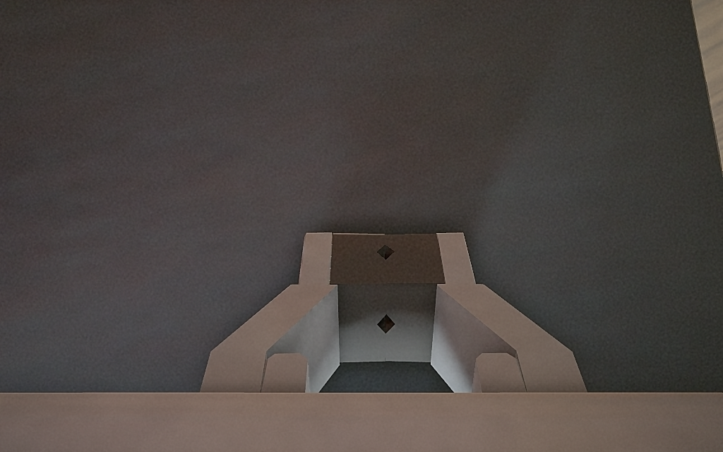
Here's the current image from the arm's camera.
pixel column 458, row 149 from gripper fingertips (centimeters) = 3.1
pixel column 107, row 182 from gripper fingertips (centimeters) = 6.0
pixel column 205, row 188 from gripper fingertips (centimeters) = 4.0
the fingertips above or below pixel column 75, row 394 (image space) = above
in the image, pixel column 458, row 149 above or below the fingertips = above
